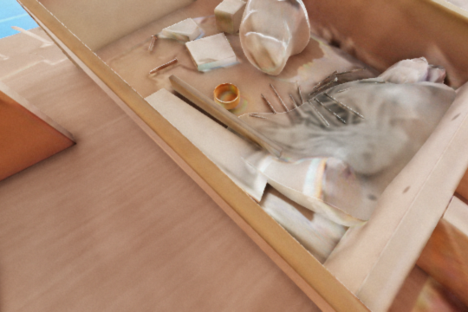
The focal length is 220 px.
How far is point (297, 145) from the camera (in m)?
0.211
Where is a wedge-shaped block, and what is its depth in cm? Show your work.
Location: (179, 30)
Edge pixels: (170, 38), (198, 26)
Size in pixels = sqrt((198 - 170)**2 + (38 - 26)**2) = 30 px
Real size ~ 3.9 cm
Depth = focal length * real size / size in pixels = 220 * 3.9 / 30 = 28.6 cm
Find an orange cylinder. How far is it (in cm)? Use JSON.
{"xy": [226, 94], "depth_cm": 24.0}
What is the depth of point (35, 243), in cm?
18.0
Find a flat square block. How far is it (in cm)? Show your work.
Location: (217, 56)
Edge pixels: (191, 57), (230, 46)
Size in pixels = sqrt((230 - 191)**2 + (57 - 46)**2) = 41 px
Real size ~ 5.0 cm
Depth = focal length * real size / size in pixels = 220 * 5.0 / 41 = 26.8 cm
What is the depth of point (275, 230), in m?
0.104
